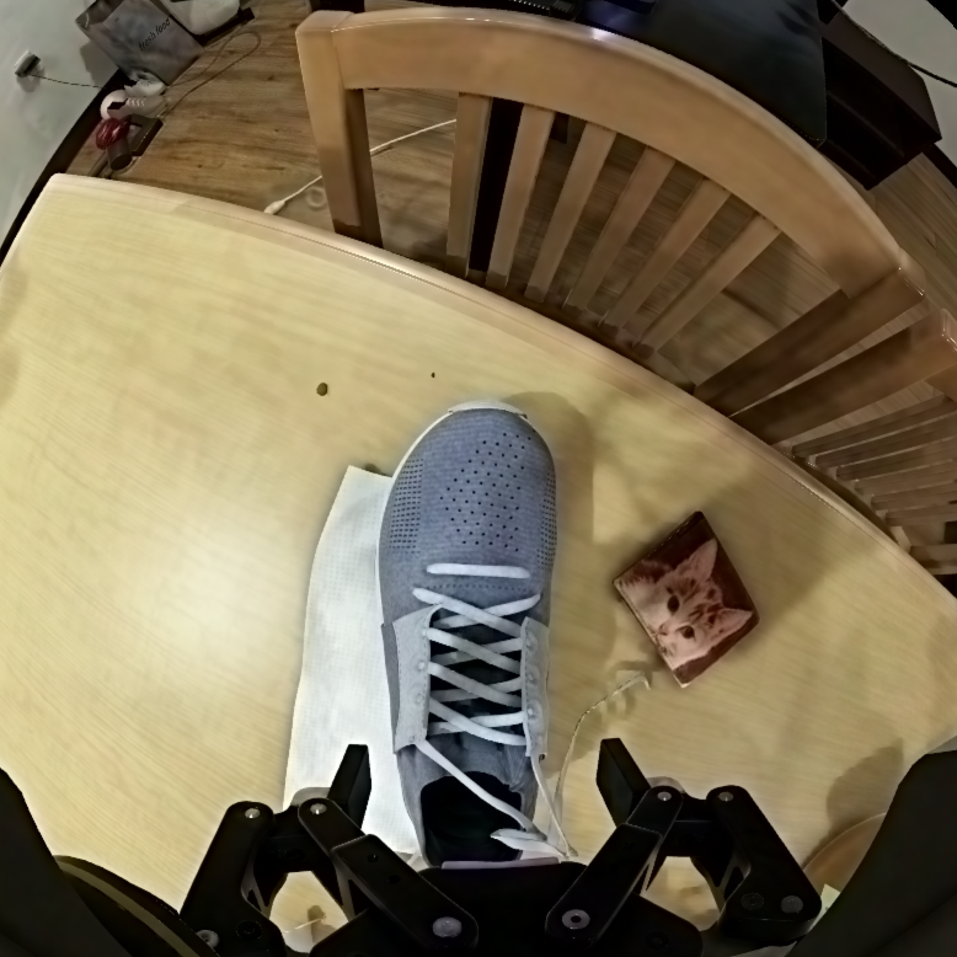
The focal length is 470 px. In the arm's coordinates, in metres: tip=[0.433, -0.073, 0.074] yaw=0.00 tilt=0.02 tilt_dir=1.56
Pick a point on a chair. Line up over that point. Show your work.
Chair: pixel (880, 370)
Where the gripper would land: (480, 703)
Gap right in the picture ≈ 0.319 m
Gap up in the picture ≈ 0.197 m
Picture right, in the arm's axes = (cos(yaw), sin(yaw)) = (cos(0.00), sin(0.00)) = (1.000, 0.000)
Picture up, in the arm's axes = (-sin(yaw), cos(yaw)) = (0.000, 1.000)
Move = gap right · picture right + gap up · picture up = 0.319 · (1.000, 0.000) + 0.197 · (0.000, 1.000) = (0.319, 0.197) m
Goal = tip + move = (0.433, -0.073) + (0.319, 0.197) = (0.752, 0.124) m
Distance to move = √(0.319² + 0.197²) = 0.375 m
Lined up before moving (within 0.02 m)? 0.375 ≥ 0.02, so no
